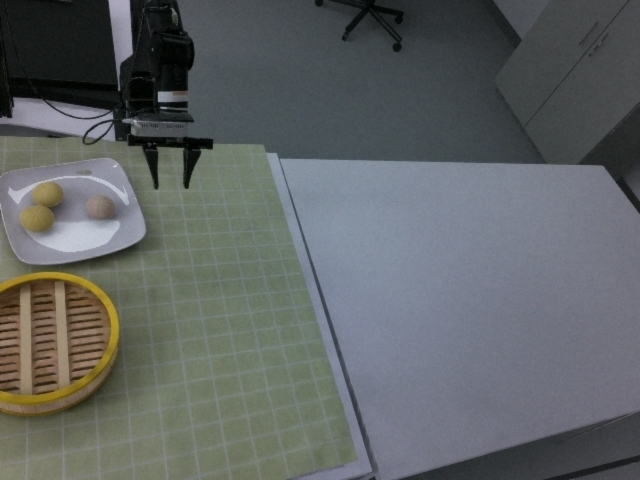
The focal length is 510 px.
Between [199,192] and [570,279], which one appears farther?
[570,279]

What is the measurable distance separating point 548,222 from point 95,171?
1.212 metres

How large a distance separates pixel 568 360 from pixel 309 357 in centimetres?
63.9

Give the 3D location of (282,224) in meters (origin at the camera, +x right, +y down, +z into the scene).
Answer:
(-0.085, -0.035, 1.155)

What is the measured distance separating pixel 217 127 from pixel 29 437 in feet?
5.920

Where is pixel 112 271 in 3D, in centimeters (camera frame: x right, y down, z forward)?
(-38.9, 5.9, 95.4)

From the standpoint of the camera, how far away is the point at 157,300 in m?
0.951

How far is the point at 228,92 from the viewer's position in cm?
253.8

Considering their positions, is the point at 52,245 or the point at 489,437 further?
the point at 489,437

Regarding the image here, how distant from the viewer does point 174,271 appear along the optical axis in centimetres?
99.7

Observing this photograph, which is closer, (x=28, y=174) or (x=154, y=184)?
(x=154, y=184)

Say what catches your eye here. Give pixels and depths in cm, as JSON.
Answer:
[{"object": "yellow steamed bun", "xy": [40, 222], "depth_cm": 92.8}, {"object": "bamboo steamer basket", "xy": [21, 287], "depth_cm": 83.7}]

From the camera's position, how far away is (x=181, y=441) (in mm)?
820

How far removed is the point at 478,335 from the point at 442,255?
217 mm

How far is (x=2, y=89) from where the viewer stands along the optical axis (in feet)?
3.493

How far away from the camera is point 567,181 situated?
1.643 metres

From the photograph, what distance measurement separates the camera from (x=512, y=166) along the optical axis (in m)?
1.593

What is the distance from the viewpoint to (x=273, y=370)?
0.941 metres
